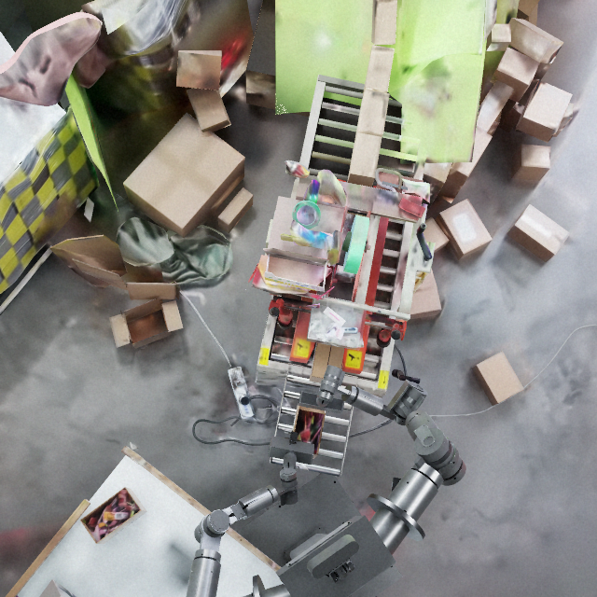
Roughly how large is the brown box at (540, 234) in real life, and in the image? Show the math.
True span ≈ 23.7 cm
Edges: (517, 218), (559, 248)
Apparent span = sqrt((559 - 517)^2 + (248 - 218)^2) = 52 px
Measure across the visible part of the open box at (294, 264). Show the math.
True span ≈ 12.5 cm
Edges: (290, 285), (297, 252)
Apparent span = sqrt((297 - 290)^2 + (285 - 252)^2) = 34 px
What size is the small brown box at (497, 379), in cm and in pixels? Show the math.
True span ≈ 19.8 cm
Edges: (486, 359), (508, 397)
Apparent span = sqrt((508 - 486)^2 + (397 - 359)^2) = 44 px
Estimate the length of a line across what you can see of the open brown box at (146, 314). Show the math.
True span ≈ 31.5 cm
Edges: (109, 317), (178, 312)
Apparent span = sqrt((178 - 109)^2 + (317 - 312)^2) = 69 px
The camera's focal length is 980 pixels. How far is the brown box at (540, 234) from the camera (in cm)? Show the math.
Distance from the camera = focal length * true span / apparent span = 980 * 23.7 / 52 = 446.7 cm
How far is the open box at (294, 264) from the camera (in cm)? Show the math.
Distance from the camera = focal length * true span / apparent span = 980 * 12.5 / 34 = 360.3 cm
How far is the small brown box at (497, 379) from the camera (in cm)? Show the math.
Distance from the camera = focal length * true span / apparent span = 980 * 19.8 / 44 = 441.0 cm
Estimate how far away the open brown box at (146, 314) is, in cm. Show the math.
Distance from the camera = focal length * true span / apparent span = 980 * 31.5 / 69 = 447.4 cm
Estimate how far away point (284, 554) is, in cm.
393.6
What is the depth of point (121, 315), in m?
4.426
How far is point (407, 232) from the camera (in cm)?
412.8
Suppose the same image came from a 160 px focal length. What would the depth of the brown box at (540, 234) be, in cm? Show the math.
Distance from the camera = focal length * true span / apparent span = 160 * 23.7 / 52 = 72.9 cm
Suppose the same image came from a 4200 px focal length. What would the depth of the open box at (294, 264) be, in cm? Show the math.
Distance from the camera = focal length * true span / apparent span = 4200 * 12.5 / 34 = 1544.1 cm
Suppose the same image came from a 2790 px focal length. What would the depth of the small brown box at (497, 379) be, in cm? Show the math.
Distance from the camera = focal length * true span / apparent span = 2790 * 19.8 / 44 = 1255.5 cm
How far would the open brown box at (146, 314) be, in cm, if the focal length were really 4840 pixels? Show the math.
Distance from the camera = focal length * true span / apparent span = 4840 * 31.5 / 69 = 2209.6 cm
